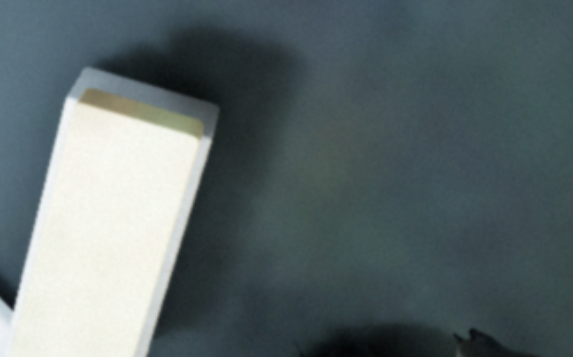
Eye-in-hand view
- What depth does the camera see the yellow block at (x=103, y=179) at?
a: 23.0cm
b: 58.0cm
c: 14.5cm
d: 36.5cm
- a: 23.0cm
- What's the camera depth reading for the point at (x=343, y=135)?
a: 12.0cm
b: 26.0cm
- b: 26.0cm
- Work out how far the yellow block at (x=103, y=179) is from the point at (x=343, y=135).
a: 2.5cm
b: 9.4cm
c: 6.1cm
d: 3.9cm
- c: 6.1cm
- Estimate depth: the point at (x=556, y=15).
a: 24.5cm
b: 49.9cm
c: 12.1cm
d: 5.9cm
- a: 24.5cm
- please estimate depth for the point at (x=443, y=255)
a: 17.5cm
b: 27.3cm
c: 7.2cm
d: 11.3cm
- b: 27.3cm
